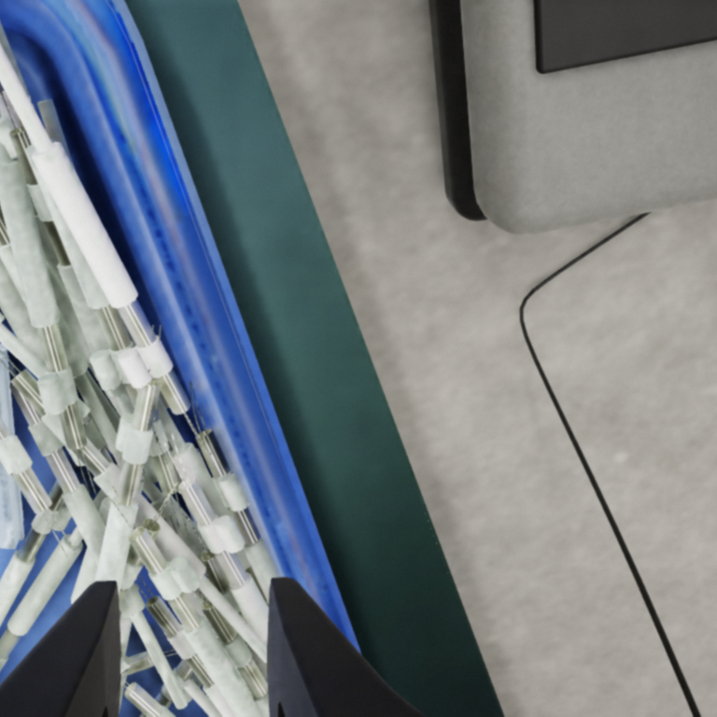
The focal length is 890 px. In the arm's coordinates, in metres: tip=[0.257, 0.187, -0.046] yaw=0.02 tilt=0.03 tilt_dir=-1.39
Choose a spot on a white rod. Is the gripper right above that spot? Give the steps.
White rod: at (34, 262)
Where the gripper would land: (194, 429)
Error right in the image ≈ -0.025 m
Error up in the image ≈ 0.029 m
Image right, in the arm's axes = (cos(yaw), sin(yaw)) = (cos(0.02), sin(0.02)) = (1.000, 0.020)
Image up, in the arm's axes = (-sin(yaw), cos(yaw)) = (-0.020, 1.000)
Move = error right × image right + error up × image up = -0.025 × (1.000, 0.020) + 0.029 × (-0.020, 1.000) = (-0.026, 0.029) m
New position = tip + move = (0.257, 0.187) + (-0.026, 0.029) = (0.231, 0.216) m
Distance to move = √((-0.026)² + 0.029²) = 0.039 m
Lined up (within 0.02 m)? 0.039 ≥ 0.02, so no
